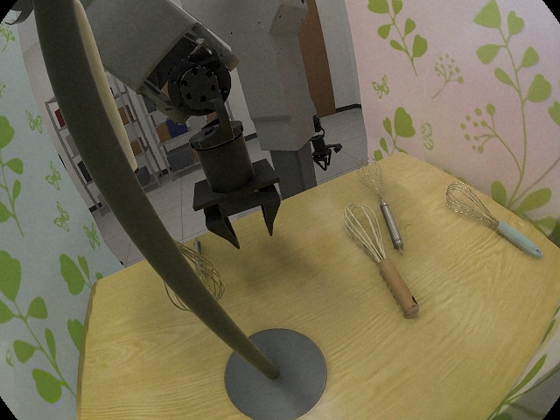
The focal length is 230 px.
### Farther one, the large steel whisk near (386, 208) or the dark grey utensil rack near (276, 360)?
the large steel whisk

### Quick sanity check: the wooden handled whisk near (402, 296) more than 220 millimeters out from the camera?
yes

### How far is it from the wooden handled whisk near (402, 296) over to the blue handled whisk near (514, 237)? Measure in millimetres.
approx. 290 millimeters

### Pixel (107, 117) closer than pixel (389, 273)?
yes

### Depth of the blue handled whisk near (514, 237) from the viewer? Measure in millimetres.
approx. 281 millimeters

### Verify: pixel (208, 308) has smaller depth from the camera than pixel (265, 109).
yes

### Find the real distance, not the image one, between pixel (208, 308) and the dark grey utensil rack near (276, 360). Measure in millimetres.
approx. 203 millimeters

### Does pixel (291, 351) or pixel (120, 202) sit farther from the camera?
pixel (291, 351)

